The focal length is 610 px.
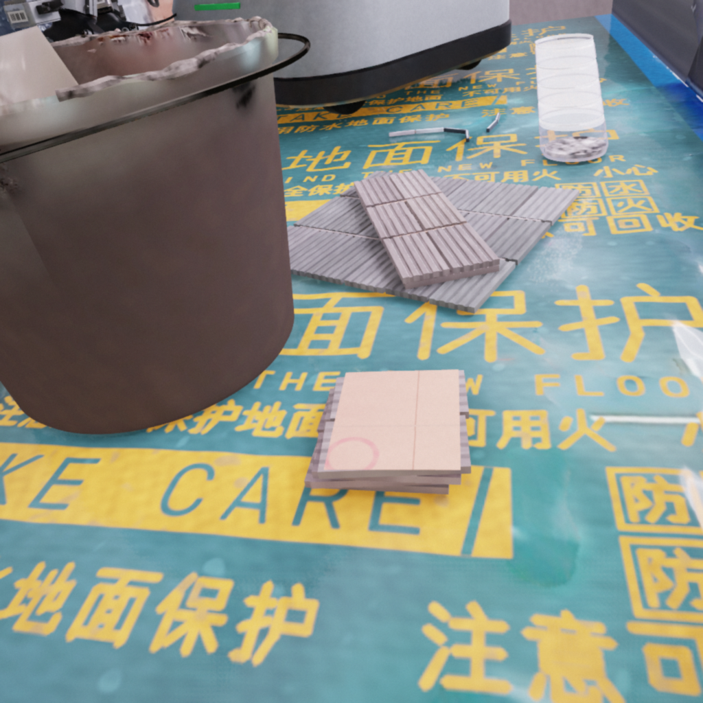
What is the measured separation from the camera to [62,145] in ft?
1.141

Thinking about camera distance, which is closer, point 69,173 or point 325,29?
point 69,173

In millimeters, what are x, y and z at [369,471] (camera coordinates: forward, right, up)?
(373, 11, -74)

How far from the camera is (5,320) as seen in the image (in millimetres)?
414

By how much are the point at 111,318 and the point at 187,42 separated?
315 mm

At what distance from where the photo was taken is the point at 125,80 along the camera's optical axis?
0.344 m

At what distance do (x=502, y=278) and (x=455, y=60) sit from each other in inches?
30.20

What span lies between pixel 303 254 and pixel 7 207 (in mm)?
362

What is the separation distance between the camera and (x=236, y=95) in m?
0.407

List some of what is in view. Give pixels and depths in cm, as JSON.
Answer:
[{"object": "translucent ribbed container", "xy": [560, 98], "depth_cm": 77.7}, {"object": "mortar bucket", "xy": [197, 271], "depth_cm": 42.6}]

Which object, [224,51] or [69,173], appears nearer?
[69,173]

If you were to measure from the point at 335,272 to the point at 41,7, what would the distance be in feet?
1.439

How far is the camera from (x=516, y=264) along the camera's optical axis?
612mm

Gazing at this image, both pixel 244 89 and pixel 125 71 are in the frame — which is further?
pixel 125 71

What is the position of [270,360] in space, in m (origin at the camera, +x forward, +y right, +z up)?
(0.519, -0.070, -0.008)

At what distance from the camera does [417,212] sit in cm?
70.7

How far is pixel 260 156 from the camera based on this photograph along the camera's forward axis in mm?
447

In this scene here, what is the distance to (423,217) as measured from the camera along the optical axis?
693mm
